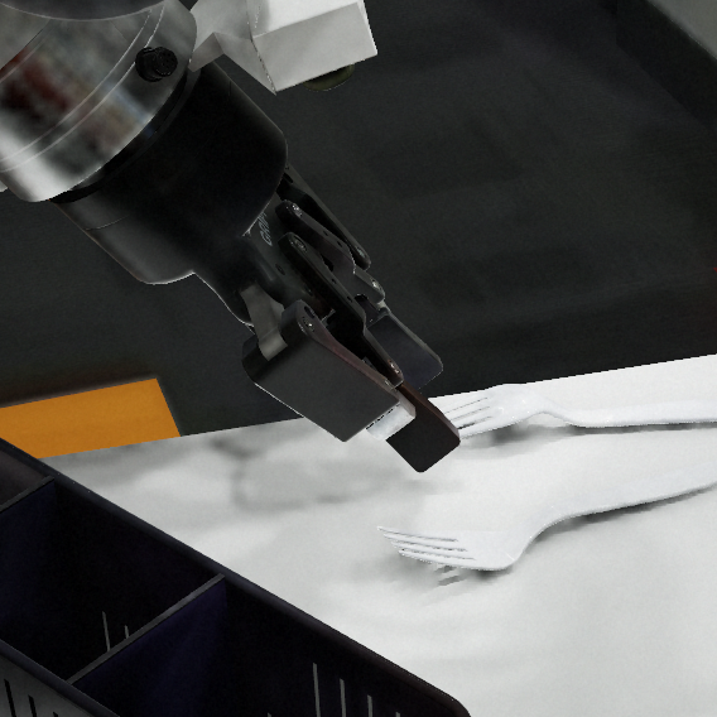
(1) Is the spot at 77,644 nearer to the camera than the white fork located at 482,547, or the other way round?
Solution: spot at 77,644
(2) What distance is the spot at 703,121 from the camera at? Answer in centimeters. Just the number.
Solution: 252.5
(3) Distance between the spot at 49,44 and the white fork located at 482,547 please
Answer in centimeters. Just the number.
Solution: 23.8
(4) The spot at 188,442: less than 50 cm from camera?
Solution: No
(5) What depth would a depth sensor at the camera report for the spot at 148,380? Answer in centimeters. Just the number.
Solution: 209.1
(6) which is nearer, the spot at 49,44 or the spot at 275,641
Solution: spot at 275,641
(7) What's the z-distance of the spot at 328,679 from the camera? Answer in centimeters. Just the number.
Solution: 56.4
